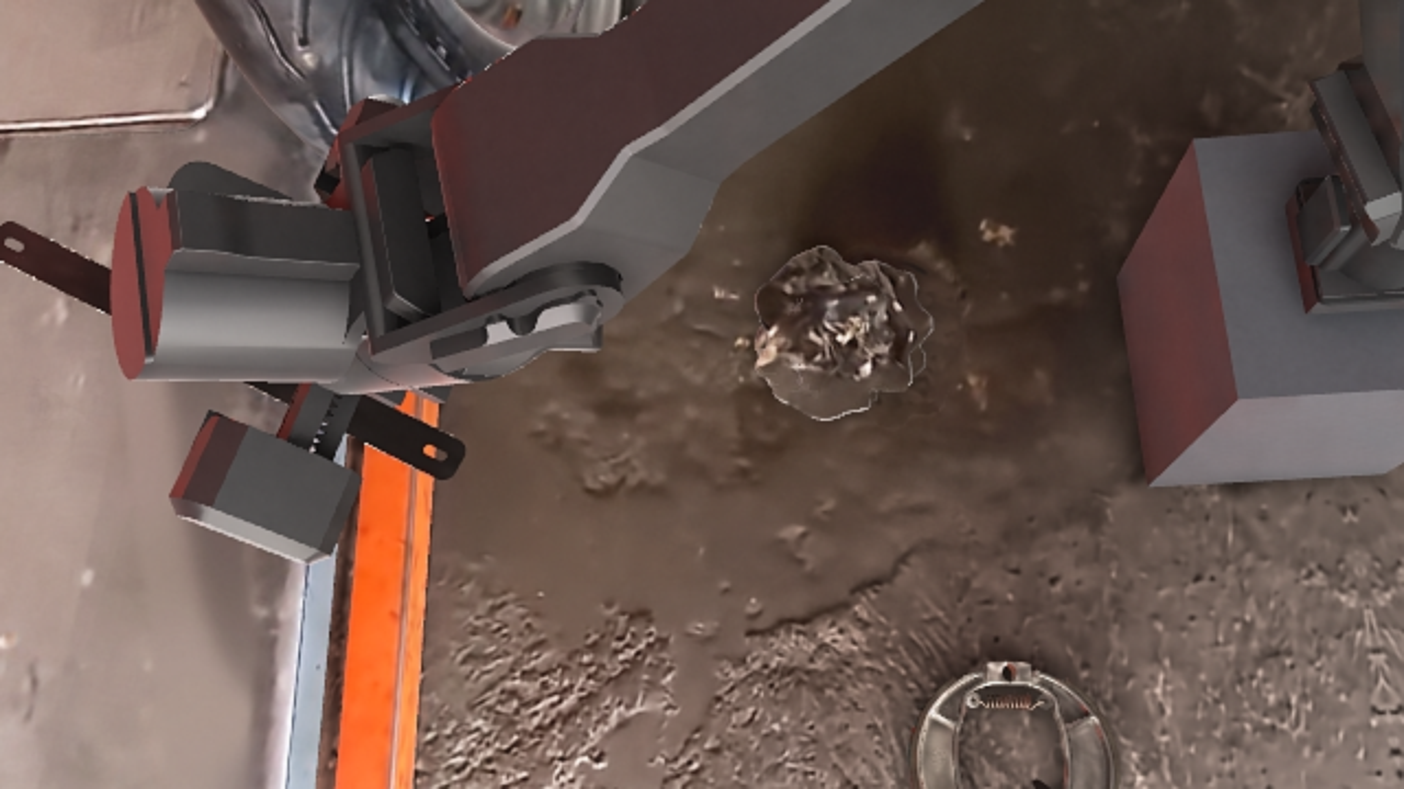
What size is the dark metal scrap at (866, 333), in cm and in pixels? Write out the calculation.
Real span ~ 11.1 cm
Endpoints: (757, 333), (929, 333)
Span in pixels = 929 - 757 = 172 px
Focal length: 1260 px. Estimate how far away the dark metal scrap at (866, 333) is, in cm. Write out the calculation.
Depth = focal length * real span / span in pixels = 1260 * 11.1 / 172 = 81.3 cm
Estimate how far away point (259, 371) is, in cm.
38.0
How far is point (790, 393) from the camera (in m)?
0.812
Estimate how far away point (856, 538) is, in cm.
78.9
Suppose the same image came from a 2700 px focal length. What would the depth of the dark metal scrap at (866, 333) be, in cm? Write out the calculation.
Depth = focal length * real span / span in pixels = 2700 * 11.1 / 172 = 174.2 cm
